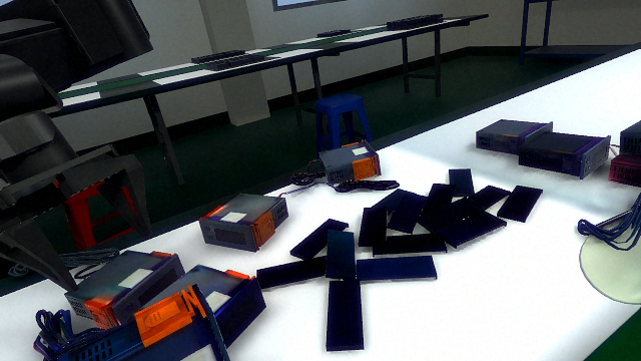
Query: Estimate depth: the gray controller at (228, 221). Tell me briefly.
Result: Estimated at 41.8 centimeters.
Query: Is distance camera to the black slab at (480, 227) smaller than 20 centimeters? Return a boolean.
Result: false
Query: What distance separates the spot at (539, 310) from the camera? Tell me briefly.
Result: I'd say 28.0 centimeters.
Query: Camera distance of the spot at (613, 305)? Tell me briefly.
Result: Depth: 27.4 centimeters.
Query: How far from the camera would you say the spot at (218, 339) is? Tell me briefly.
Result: 23.1 centimeters from the camera.
